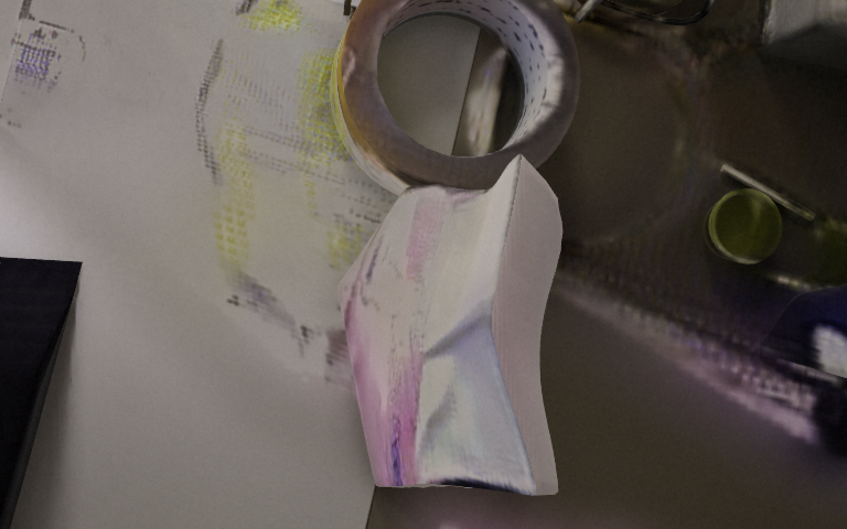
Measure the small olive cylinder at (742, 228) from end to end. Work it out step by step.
True span: about 3.8 cm
Edge pixels: (716, 255), (771, 200)
Span in the image = sqrt((771 - 716)^2 + (255 - 200)^2) = 78 px
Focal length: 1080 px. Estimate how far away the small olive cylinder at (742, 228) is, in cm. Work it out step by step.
Depth = focal length * true span / span in the image = 1080 * 3.8 / 78 = 52.6 cm
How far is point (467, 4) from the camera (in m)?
0.52
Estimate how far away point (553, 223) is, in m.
0.40
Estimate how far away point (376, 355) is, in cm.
47.9
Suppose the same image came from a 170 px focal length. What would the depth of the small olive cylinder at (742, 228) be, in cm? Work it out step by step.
Depth = focal length * true span / span in the image = 170 * 3.8 / 78 = 8.3 cm
